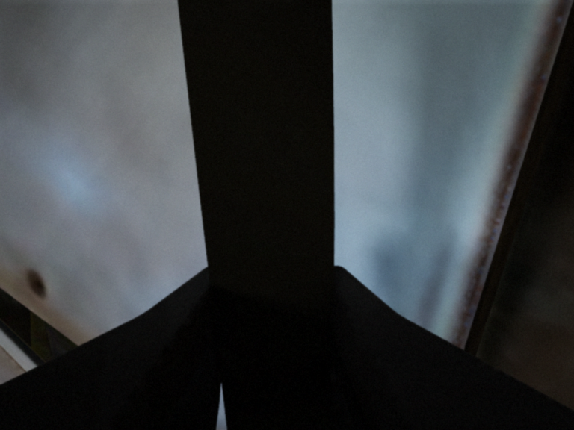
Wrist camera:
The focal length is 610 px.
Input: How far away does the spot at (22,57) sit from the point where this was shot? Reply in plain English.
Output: The depth at the spot at (22,57) is 0.359 meters.
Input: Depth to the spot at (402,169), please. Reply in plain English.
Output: In this image, the depth of the spot at (402,169) is roughly 0.224 meters.
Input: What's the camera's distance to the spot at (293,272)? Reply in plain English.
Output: The spot at (293,272) lies at roughly 0.102 meters from the camera.
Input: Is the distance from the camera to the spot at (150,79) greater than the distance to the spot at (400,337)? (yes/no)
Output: Yes
